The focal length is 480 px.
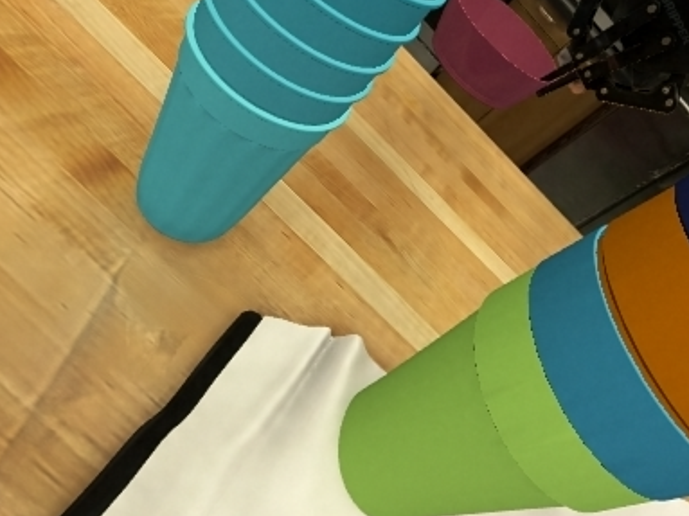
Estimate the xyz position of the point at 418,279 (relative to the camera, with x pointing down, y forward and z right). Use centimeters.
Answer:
(1.5, 36.6, 5.9)

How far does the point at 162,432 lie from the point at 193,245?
0.325ft

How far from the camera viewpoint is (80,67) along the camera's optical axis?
0.294 m

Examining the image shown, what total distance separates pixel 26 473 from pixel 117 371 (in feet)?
0.150

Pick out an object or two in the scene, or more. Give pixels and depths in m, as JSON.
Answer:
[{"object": "magenta bowl", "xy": [511, 76], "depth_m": 0.360}, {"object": "teal cup", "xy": [335, 38], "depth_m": 0.156}]

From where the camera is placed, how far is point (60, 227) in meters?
0.246

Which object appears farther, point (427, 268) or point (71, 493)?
point (427, 268)

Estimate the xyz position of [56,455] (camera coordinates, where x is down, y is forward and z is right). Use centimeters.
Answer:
(7.4, 20.6, -10.7)

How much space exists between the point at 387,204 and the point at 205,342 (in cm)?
19.0

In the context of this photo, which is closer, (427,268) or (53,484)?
(53,484)

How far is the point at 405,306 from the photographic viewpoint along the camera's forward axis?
345 mm

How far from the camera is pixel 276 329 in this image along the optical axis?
0.272 meters

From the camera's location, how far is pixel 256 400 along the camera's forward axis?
0.251 m

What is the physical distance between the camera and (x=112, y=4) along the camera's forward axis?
330 mm

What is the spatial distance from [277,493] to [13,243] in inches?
6.36

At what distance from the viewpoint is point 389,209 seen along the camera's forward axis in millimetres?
388

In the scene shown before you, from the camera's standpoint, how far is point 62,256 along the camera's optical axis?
241 millimetres

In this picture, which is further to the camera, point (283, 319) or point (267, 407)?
point (283, 319)
